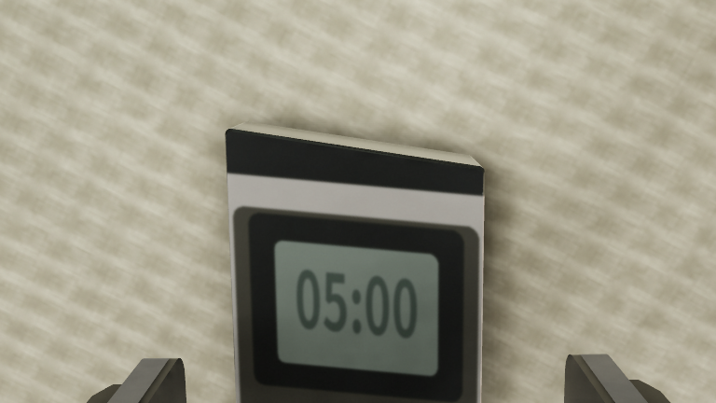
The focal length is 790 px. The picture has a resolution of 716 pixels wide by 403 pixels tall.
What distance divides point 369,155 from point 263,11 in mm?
45

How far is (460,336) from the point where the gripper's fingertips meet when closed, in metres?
0.028

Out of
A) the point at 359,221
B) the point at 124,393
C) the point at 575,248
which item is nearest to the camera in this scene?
the point at 124,393

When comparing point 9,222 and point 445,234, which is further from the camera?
point 9,222

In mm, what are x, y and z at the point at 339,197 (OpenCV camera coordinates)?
(-4, -1, 164)

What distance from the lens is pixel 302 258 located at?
0.167 meters

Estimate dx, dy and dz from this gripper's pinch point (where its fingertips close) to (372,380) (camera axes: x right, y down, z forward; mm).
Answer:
(0, 1, 21)

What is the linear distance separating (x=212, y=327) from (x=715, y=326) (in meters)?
0.122

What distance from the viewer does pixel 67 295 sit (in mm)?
192

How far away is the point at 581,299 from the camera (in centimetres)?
18.9

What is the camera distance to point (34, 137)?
7.32 inches

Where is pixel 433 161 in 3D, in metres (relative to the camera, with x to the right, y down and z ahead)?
(0.016, -0.008, 0.163)

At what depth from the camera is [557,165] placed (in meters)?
0.184

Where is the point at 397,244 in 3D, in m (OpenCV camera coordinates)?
(0.008, 0.009, 0.166)

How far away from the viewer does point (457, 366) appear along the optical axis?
0.170 meters

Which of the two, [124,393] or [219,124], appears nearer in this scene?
[124,393]

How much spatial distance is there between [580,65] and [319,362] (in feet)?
0.293

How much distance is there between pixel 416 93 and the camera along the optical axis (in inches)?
7.17

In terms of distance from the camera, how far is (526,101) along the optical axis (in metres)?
0.182

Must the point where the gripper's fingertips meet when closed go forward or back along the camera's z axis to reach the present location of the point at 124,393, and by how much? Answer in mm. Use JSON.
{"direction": "back", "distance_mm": 21}

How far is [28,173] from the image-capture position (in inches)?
7.38

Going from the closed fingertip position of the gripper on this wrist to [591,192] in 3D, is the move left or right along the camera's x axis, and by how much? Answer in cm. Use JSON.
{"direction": "right", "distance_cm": 5.2}

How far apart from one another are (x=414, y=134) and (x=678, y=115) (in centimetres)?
6.1

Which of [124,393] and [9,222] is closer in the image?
[124,393]

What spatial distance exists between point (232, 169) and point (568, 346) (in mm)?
92

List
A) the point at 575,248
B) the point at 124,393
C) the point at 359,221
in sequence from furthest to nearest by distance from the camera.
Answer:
the point at 575,248, the point at 359,221, the point at 124,393

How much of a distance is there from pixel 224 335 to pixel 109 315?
2.9cm
